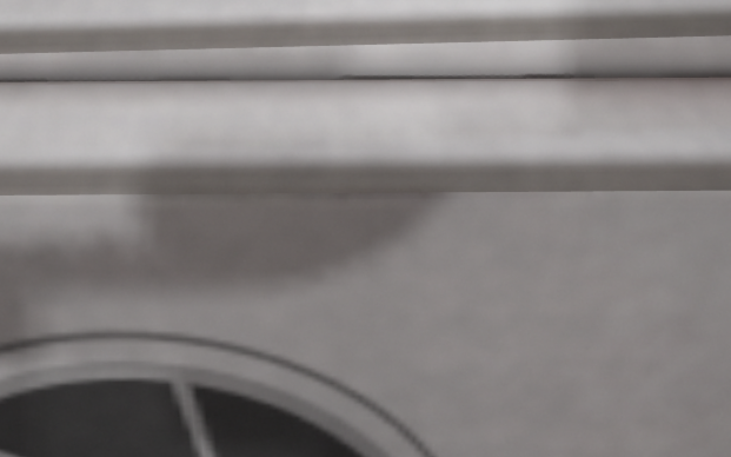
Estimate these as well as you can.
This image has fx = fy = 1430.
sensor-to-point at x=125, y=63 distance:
7 centimeters
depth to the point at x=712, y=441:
7 centimeters
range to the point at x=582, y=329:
7 centimeters
